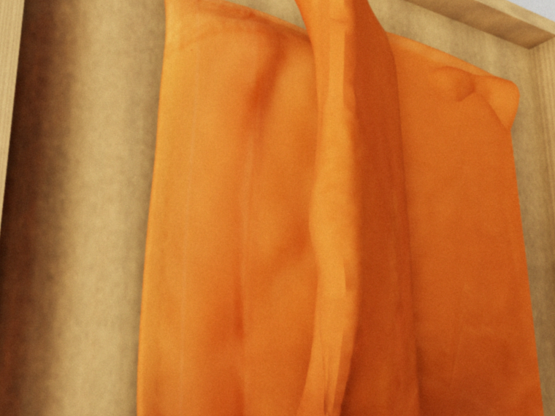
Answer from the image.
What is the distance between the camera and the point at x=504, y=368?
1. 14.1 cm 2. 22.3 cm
2. 22.3 cm
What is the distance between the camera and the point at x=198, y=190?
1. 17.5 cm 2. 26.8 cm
1. 17.5 cm
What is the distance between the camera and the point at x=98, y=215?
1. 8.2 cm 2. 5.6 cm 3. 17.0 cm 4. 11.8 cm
3. 17.0 cm
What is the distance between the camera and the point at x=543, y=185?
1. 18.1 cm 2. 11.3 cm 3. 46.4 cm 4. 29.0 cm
4. 29.0 cm
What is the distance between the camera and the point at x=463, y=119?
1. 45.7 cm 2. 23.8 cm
2. 23.8 cm
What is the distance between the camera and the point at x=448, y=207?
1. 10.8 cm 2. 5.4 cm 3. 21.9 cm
3. 21.9 cm
